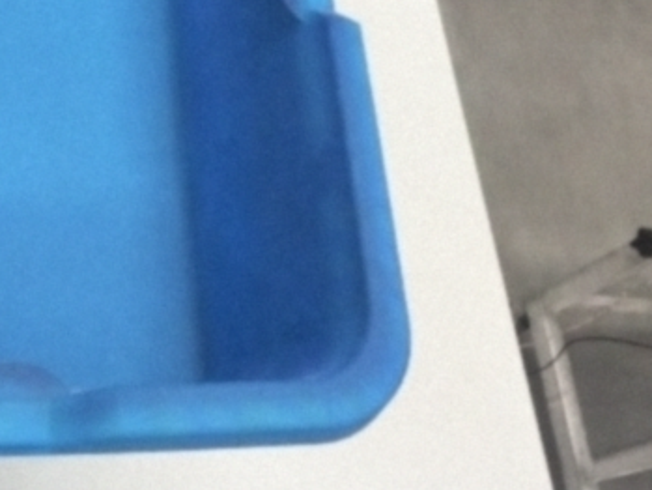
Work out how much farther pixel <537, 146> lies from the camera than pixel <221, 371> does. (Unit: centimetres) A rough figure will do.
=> 147
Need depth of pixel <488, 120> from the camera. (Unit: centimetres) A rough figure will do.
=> 170
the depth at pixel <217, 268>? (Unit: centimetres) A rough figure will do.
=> 27
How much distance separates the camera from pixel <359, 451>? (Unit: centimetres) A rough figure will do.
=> 40
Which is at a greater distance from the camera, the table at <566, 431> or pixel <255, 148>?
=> table at <566, 431>
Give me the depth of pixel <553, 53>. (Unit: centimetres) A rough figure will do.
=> 187
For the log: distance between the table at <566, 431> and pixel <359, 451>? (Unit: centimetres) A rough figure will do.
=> 101
